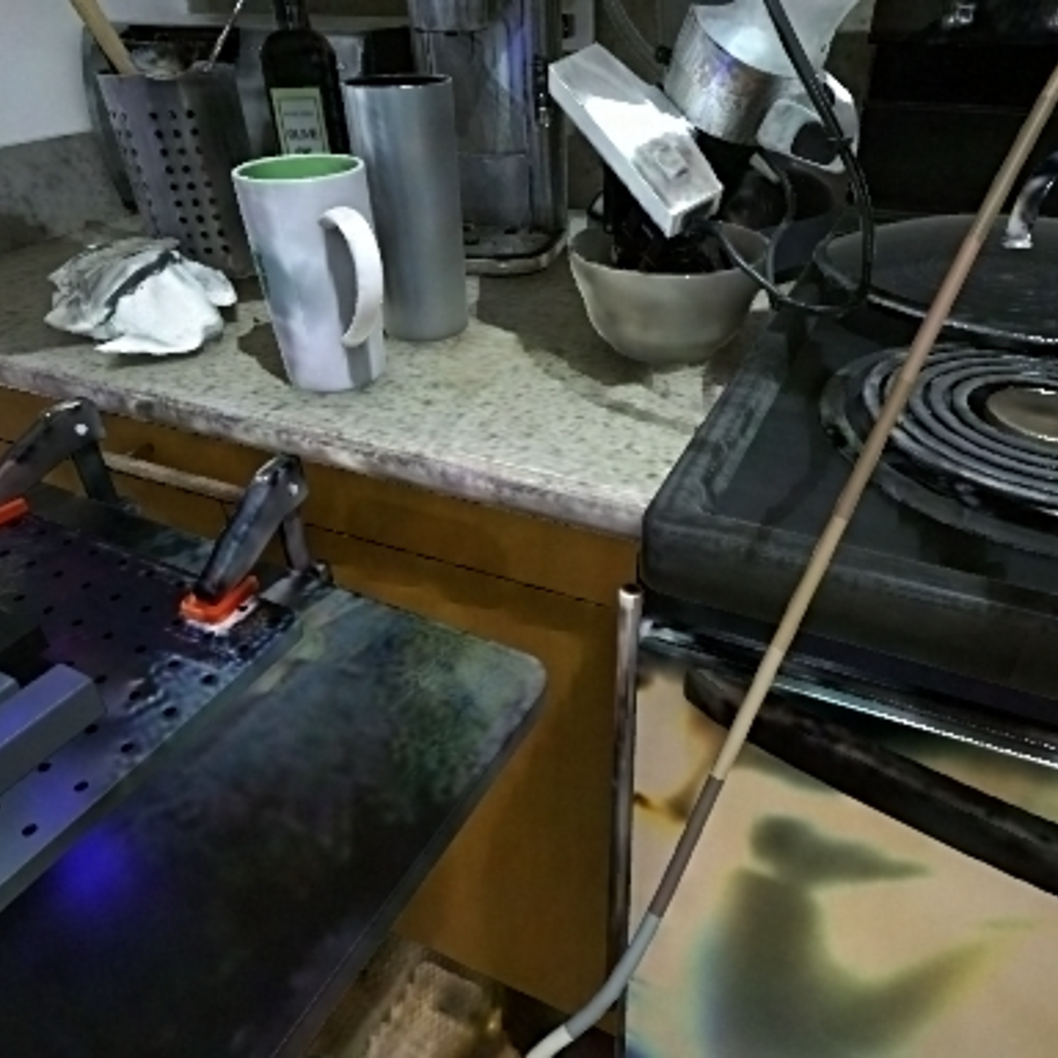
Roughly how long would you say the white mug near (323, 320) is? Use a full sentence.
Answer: Measured end to end, the white mug near (323, 320) is approximately 16 centimetres.
